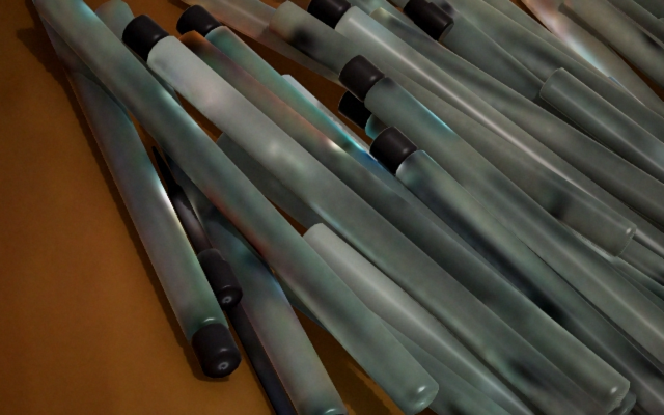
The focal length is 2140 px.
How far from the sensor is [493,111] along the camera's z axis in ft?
1.76

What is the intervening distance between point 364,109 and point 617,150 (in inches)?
2.78

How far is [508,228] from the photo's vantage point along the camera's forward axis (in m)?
0.50

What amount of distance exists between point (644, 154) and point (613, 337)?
0.253 ft

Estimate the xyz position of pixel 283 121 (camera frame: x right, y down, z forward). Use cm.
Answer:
(-1.1, -2.0, 50.1)

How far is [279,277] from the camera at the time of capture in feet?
1.55

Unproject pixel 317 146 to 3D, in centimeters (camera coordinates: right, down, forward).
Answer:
(-0.3, -1.4, 49.7)

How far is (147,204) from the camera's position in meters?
0.47

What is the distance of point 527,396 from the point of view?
46.6cm

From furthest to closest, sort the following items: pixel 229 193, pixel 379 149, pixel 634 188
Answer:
pixel 634 188 → pixel 379 149 → pixel 229 193

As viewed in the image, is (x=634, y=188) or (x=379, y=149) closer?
(x=379, y=149)

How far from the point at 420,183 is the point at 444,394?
6.0 cm

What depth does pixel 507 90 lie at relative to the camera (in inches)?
21.55

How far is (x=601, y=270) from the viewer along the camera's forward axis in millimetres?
495

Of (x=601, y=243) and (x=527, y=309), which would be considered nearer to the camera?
(x=527, y=309)

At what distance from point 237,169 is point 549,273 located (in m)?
0.08

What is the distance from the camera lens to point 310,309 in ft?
1.51
